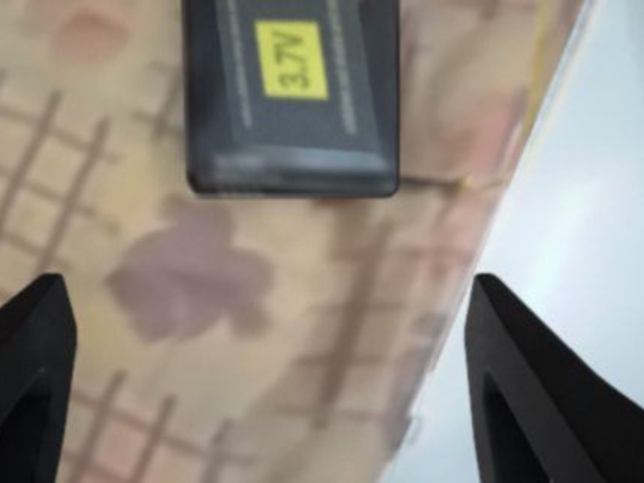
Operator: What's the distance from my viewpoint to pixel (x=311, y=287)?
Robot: Depth: 18.4 centimeters.
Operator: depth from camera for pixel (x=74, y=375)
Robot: Approximately 18.1 centimeters.
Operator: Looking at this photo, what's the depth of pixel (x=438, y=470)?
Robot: 18.2 centimeters from the camera.
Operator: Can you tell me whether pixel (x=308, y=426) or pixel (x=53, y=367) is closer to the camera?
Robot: Pretty sure it's pixel (x=53, y=367).
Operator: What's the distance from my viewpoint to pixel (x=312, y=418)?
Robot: Roughly 18.2 centimeters.
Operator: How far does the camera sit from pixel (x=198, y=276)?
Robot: Somewhere near 18.4 centimeters.
